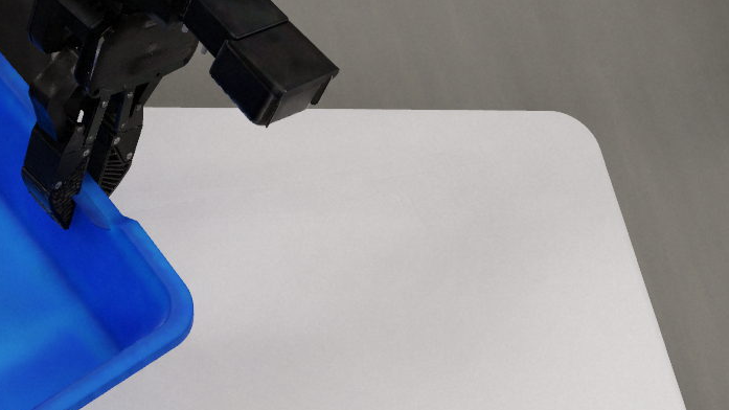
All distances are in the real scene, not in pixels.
(1) What distance separates pixel <242, 400> from pixel <264, 172>?
Solution: 191 mm
(2) I'm wondering how far pixel <354, 280> is from pixel <548, 158>.
Solution: 220 mm
(3) Need to know if pixel <71, 232> is further from the camera than pixel <173, 142>.
Solution: no
